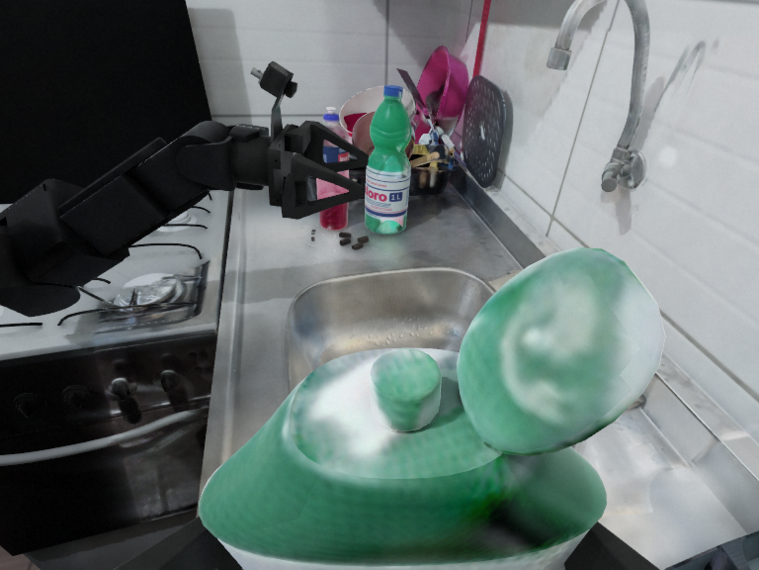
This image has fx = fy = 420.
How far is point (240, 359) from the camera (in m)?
0.581
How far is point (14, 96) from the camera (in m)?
0.879
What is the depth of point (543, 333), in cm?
5.7
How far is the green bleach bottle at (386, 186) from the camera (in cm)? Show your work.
Actual size ~ 25.6 cm
Opposite edges: (382, 234), (395, 99)
Apparent size = sqrt((395 - 382)**2 + (234 - 99)**2) = 136 px
Distance = focal length * actual size / apparent size = 420 * 25.6 / 136 = 79.1 cm
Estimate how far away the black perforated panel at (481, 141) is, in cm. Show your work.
Actual size ~ 21.4 cm
Opposite edges: (478, 182), (488, 80)
Apparent size = sqrt((488 - 478)**2 + (182 - 80)**2) = 102 px
Distance = focal length * actual size / apparent size = 420 * 21.4 / 102 = 88.1 cm
